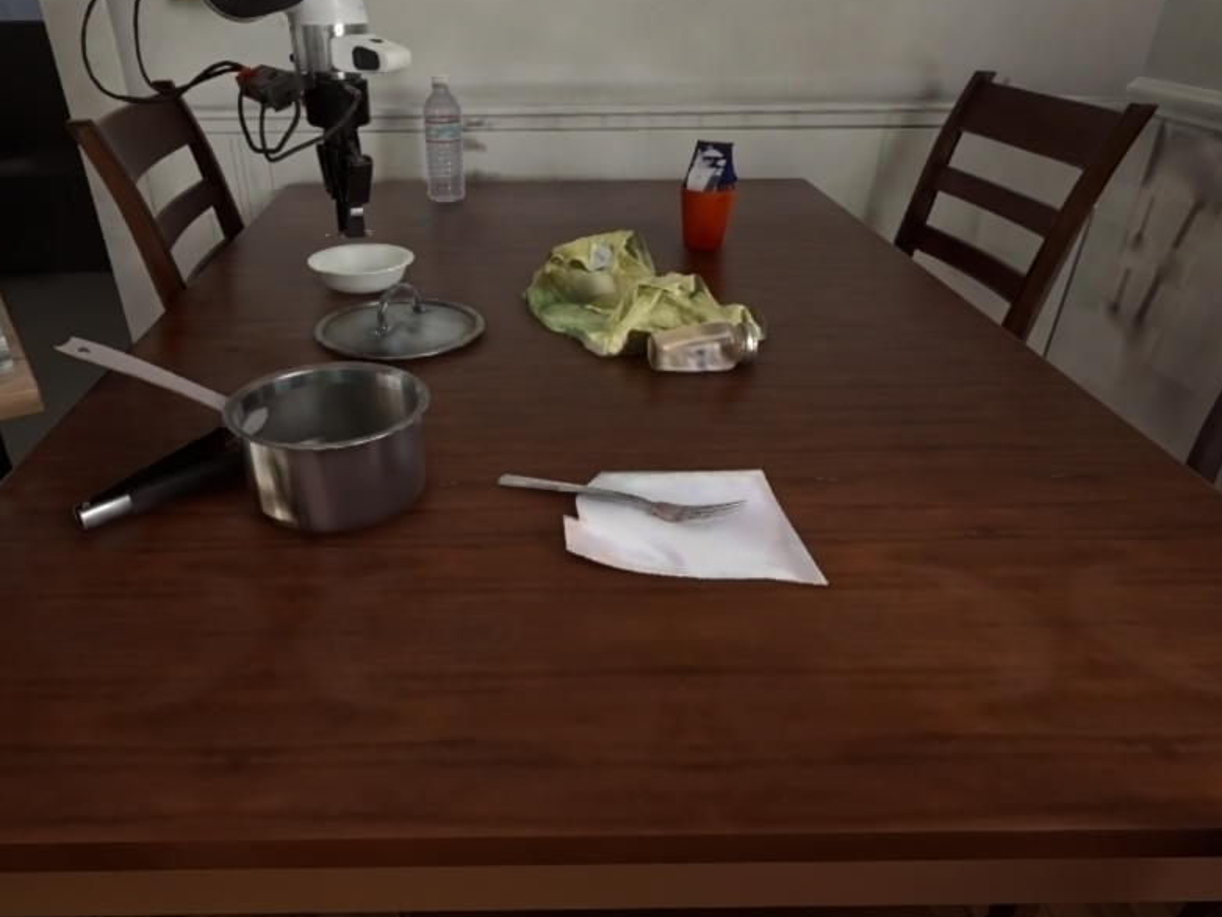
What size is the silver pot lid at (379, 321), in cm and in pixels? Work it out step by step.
Real span: about 19.0 cm
Opposite edges: (321, 321), (483, 321)
Apparent span = 483 - 321 = 162 px
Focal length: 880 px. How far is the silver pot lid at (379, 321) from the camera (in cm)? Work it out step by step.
Depth = focal length * real span / apparent span = 880 * 19.0 / 162 = 103.2 cm
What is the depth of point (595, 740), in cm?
49.0
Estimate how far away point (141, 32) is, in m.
1.56
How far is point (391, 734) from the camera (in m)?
0.50
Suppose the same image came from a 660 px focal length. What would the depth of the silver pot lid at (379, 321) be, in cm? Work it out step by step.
Depth = focal length * real span / apparent span = 660 * 19.0 / 162 = 77.4 cm
